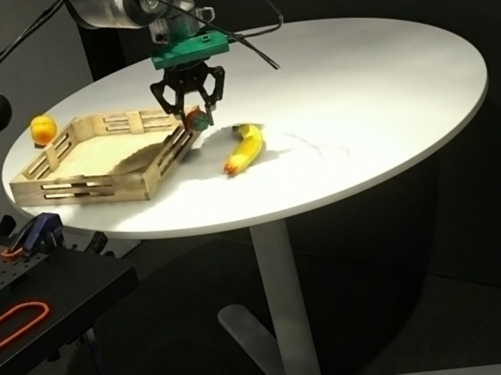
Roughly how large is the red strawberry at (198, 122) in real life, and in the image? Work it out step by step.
Physical size ≈ 4.0 cm
Opposite edges: (198, 110), (198, 132)
Apparent size = 132 − 110 = 22 px
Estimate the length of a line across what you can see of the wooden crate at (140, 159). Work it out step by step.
Physical size ≈ 30.5 cm
Opposite edges: (30, 160), (186, 152)
Apparent size = √((186 − 30)² + (160 − 152)²) = 156 px
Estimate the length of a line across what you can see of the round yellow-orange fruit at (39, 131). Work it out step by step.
Physical size ≈ 5.8 cm
Opposite edges: (32, 139), (52, 119)
Apparent size = √((52 − 32)² + (139 − 119)²) = 28 px
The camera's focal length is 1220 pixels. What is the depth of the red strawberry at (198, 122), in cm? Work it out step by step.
Distance = focal length × physical size ÷ apparent size = 1220 × 4.0 ÷ 22 = 221.8 cm
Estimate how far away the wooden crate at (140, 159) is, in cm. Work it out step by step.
Distance = focal length × physical size ÷ apparent size = 1220 × 30.5 ÷ 156 = 238.5 cm
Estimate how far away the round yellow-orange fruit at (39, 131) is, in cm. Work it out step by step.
Distance = focal length × physical size ÷ apparent size = 1220 × 5.8 ÷ 28 = 252.7 cm
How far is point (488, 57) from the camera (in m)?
2.777
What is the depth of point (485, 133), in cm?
288.1
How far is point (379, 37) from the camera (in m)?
2.705
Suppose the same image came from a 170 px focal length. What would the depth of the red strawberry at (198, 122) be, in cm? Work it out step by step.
Distance = focal length × physical size ÷ apparent size = 170 × 4.0 ÷ 22 = 30.9 cm
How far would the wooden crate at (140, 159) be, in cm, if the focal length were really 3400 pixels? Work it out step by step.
Distance = focal length × physical size ÷ apparent size = 3400 × 30.5 ÷ 156 = 664.7 cm
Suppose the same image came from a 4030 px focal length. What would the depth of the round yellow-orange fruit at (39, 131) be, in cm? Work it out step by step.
Distance = focal length × physical size ÷ apparent size = 4030 × 5.8 ÷ 28 = 834.8 cm
